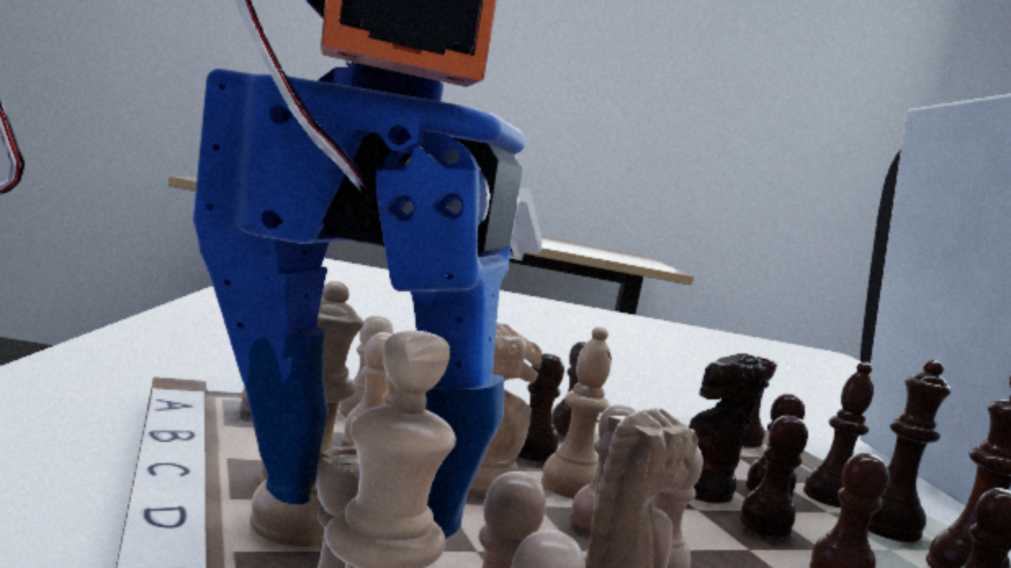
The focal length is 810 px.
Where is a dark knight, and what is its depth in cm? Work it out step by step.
Location: (723, 426)
Edges: (700, 500), (740, 353)
Size in pixels = sqrt((740 - 700)^2 + (500 - 353)^2) = 152 px
Physical size ≈ 7.2 cm
Distance from the camera = focal length * physical size / size in pixels = 810 * 7.2 / 152 = 38.4 cm
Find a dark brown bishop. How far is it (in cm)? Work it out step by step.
Location: (859, 383)
Edges: (819, 502), (870, 365)
Size in pixels = sqrt((870 - 819)^2 + (502 - 365)^2) = 146 px
Physical size ≈ 7.5 cm
Distance from the camera = focal length * physical size / size in pixels = 810 * 7.5 / 146 = 41.6 cm
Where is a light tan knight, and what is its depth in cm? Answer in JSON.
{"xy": [617, 539], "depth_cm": 22.0}
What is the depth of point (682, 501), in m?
0.274
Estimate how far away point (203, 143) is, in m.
0.172
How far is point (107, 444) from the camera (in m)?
0.342
